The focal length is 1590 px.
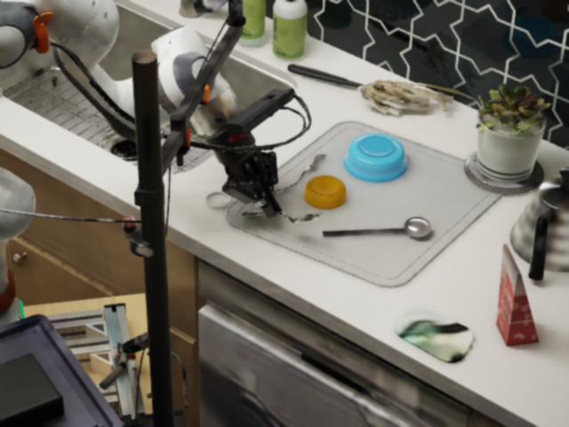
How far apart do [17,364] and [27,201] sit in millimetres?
263

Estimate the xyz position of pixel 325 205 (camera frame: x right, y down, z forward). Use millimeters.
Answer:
(73, -15, 2797)

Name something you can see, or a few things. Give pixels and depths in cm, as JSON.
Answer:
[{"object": "sink grid rack", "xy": [52, 79], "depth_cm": 350.1}, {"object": "blue bowl", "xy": [380, 160], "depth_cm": 285.6}, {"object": "potted plant", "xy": [516, 118], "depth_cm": 283.7}, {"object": "green hand soap bottle", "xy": [290, 36], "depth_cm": 313.9}, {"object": "red box", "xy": [513, 302], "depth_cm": 248.2}, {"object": "dish brush", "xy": [398, 93], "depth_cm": 302.8}]

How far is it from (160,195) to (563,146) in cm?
97.3

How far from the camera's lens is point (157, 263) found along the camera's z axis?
237.5cm

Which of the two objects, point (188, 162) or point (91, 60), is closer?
point (91, 60)

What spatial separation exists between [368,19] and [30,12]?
39.10 inches

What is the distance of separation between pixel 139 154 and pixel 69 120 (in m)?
1.201

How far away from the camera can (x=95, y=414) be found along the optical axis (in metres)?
2.351

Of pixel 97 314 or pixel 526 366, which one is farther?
pixel 97 314

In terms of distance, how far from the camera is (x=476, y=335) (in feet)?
8.399

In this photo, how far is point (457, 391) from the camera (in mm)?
2486

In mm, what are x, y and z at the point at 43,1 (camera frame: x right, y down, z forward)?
(-353, -310, 2323)

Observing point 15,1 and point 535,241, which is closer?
point 15,1

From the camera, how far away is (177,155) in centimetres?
245.5

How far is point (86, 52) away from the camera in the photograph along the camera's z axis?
2.420m

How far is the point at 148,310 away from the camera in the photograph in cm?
244.2

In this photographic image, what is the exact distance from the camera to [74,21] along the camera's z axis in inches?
92.96
